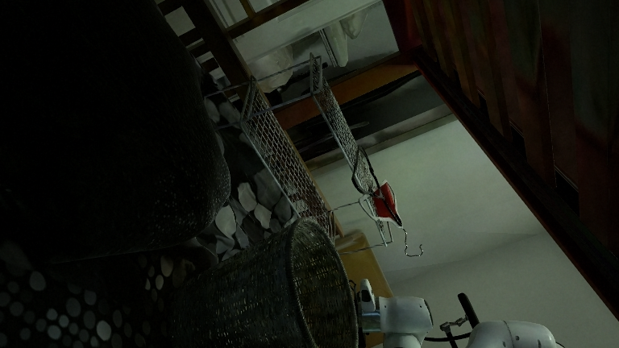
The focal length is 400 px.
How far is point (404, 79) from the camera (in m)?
2.586
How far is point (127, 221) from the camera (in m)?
0.555
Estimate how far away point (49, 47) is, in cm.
48.0
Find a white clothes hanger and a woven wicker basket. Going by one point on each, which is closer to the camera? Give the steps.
White clothes hanger: pixel (359, 201), depth ≈ 96.0 cm
Woven wicker basket: pixel (249, 263), depth ≈ 66.0 cm
Compare the depths: 66.0 < 96.0
Closer: woven wicker basket
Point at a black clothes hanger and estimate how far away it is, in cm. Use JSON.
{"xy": [380, 195], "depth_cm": 110.5}
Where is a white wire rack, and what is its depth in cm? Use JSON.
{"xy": [250, 108], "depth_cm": 96.5}
